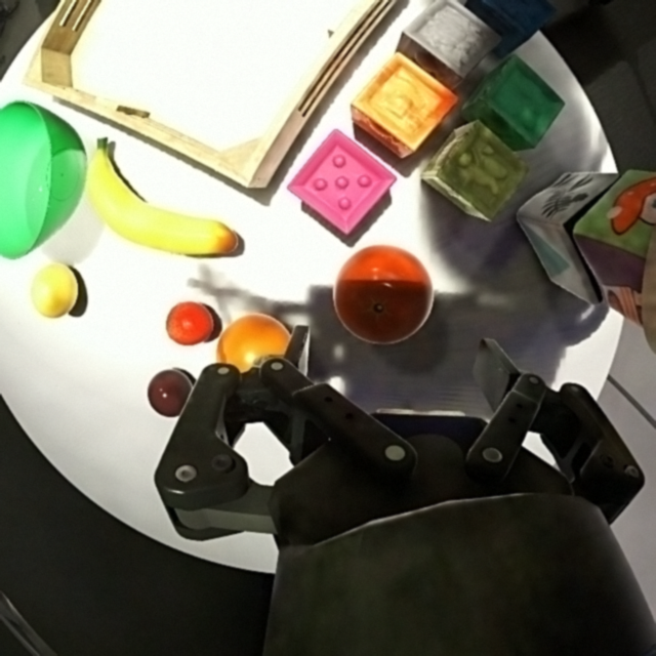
1. If you stretched a string from the yellow banana located at (192, 232) straight to the yellow-green building block located at (472, 178), how long would it be?
212 mm
2. Distance of the orange building block located at (397, 118) from the lens?
184 mm
3. Is the camera closer to point (47, 503) than to the pink building block located at (335, 168)? Answer yes or no.
no
4. If you measured straight from the pink building block located at (335, 168) to point (304, 17) with a ruler, what would you get?
152 mm
5. hey which is further back, the yellow banana located at (192, 232) or the green building block located at (501, 106)
the yellow banana
